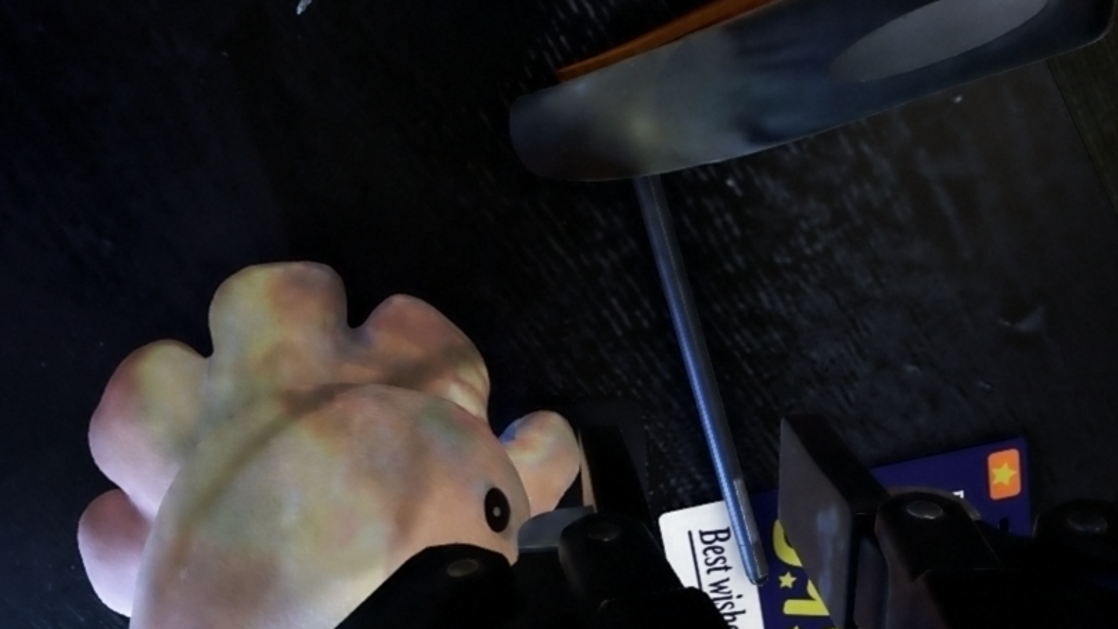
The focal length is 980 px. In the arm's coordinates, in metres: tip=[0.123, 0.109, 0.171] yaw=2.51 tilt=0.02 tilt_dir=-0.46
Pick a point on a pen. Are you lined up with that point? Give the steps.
Pen: at (681, 297)
Spot straight below the gripper: (618, 263)
Gap right in the image ≈ 0.019 m
Gap up in the image ≈ -0.011 m
Image right, in the arm's axes = (cos(yaw), sin(yaw)) = (cos(2.51), sin(2.51)) = (-0.807, 0.590)
Image up, in the arm's axes = (-sin(yaw), cos(yaw)) = (-0.590, -0.807)
Move = gap right × image right + gap up × image up = 0.019 × (-0.807, 0.590) + (-0.011) × (-0.590, -0.807) = (-0.009, 0.020) m
New position = tip + move = (0.123, 0.109) + (-0.009, 0.020) = (0.114, 0.129) m
Length of the move = √((-0.009)² + 0.020²) = 0.022 m
Lined up (within 0.02 m)? 0.022 ≥ 0.02, so no
